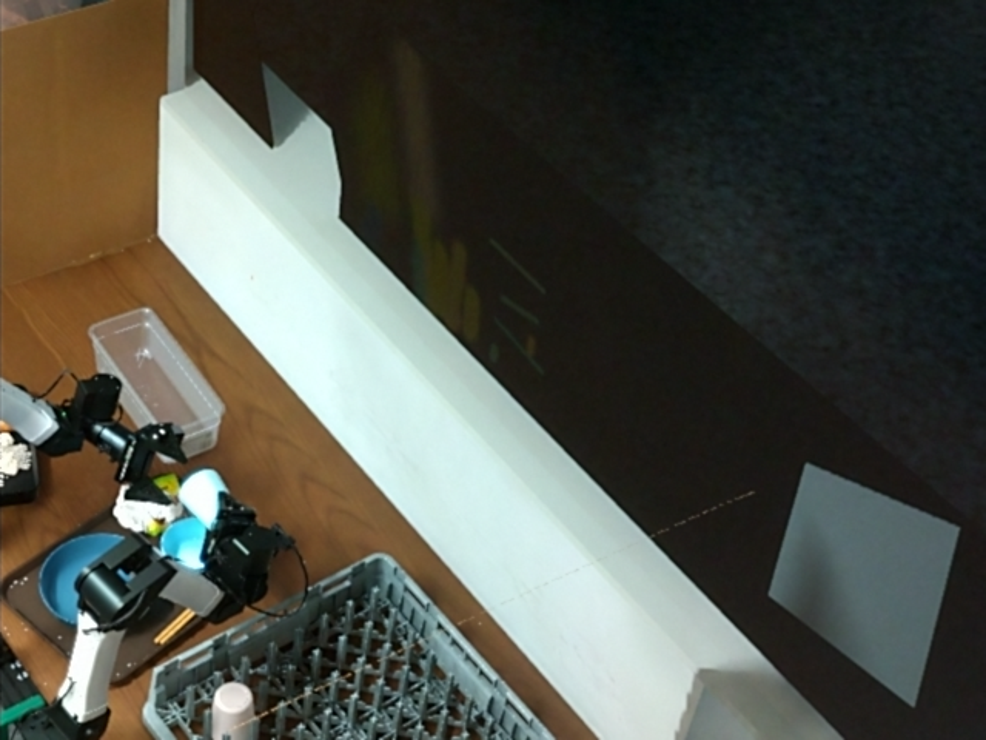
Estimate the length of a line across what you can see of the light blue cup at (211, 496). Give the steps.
Real size ≈ 6.8 cm
Edges: (194, 514), (223, 484)
Apparent size = √((223 − 194)² + (514 − 484)²) = 42 px
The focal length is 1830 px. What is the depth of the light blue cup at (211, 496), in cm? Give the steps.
Distance from the camera = focal length × real size / apparent size = 1830 × 6.8 / 42 = 296.3 cm
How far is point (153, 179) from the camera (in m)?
3.72
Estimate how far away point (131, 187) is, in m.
3.70
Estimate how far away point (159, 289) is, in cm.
372.5
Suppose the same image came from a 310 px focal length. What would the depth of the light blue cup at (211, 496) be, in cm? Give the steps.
Distance from the camera = focal length × real size / apparent size = 310 × 6.8 / 42 = 50.2 cm
